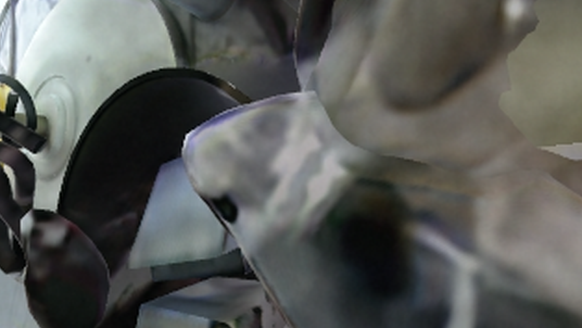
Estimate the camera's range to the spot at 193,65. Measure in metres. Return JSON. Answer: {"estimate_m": 0.367}
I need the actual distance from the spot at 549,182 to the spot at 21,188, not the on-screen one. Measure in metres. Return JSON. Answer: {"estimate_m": 0.296}
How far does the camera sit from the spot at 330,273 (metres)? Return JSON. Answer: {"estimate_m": 0.125}
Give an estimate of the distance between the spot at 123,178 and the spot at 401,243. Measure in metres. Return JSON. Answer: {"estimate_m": 0.254}
